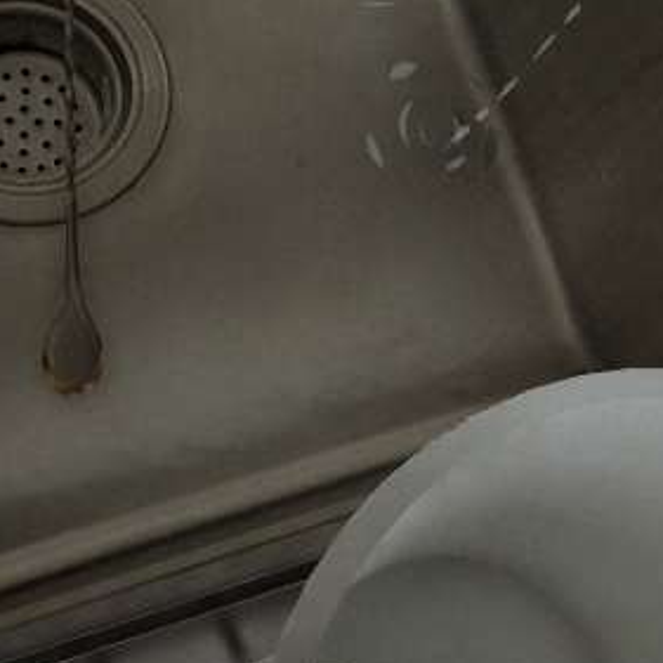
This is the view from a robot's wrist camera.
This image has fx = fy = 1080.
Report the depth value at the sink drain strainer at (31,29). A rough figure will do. 43cm
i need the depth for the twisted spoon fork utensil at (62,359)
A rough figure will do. 39cm
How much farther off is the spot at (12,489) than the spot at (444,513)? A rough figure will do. 23cm
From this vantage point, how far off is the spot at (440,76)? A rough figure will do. 45cm
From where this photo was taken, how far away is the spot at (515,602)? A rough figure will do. 18cm
